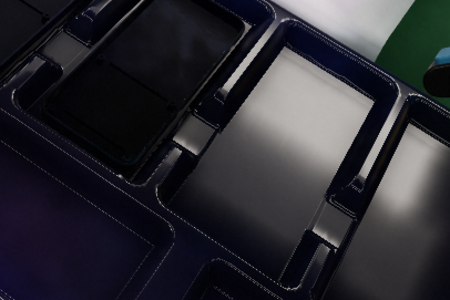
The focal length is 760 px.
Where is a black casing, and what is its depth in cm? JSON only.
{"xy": [181, 52], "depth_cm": 39.4}
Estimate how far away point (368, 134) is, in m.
0.384
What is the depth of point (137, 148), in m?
0.351
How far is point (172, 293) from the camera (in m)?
0.300
